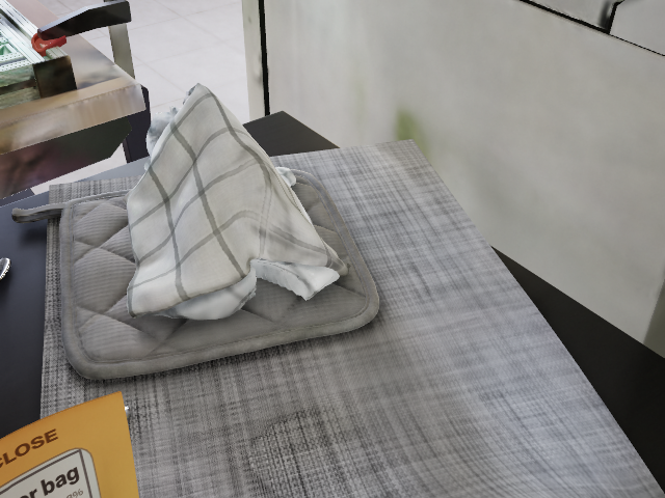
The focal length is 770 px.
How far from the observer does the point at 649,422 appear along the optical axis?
0.462 meters

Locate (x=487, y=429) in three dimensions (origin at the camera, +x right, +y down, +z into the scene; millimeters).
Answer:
(91, 106, 455)

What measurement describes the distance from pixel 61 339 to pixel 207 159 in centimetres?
15.5

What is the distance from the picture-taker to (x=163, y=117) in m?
0.583

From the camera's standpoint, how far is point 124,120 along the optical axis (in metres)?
0.870

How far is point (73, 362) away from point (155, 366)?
52 mm

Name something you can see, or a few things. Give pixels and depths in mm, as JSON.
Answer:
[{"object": "white checkered towel", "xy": [242, 215], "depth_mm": 503}]

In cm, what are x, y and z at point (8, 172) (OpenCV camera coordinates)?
(-34.3, -8.1, 82.1)

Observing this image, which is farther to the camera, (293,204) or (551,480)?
(293,204)

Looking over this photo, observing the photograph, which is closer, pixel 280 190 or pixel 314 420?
pixel 314 420

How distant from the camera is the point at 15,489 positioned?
230 millimetres

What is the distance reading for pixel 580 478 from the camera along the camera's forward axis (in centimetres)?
42.1

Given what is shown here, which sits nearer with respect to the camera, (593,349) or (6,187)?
(593,349)

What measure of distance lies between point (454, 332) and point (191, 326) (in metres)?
0.175

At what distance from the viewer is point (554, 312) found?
53.9 centimetres

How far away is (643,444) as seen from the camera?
1.473 feet

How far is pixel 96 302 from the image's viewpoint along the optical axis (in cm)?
52.9

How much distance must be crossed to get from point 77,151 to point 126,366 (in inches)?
17.40
